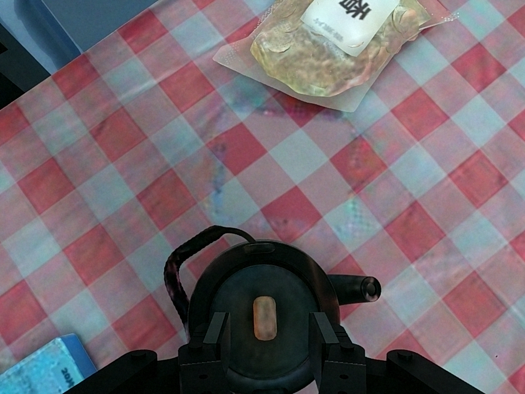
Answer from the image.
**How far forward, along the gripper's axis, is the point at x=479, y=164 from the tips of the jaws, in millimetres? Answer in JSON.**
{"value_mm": 128}

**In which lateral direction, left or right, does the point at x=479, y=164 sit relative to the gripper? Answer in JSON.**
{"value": "right"}

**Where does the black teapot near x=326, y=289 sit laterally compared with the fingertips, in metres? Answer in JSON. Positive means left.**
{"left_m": -0.03}

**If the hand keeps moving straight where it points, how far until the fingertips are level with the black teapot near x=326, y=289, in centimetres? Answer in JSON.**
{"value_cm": 4}

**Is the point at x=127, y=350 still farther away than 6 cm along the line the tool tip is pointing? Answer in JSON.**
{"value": true}

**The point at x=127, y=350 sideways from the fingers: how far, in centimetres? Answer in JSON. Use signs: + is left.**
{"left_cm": 9}

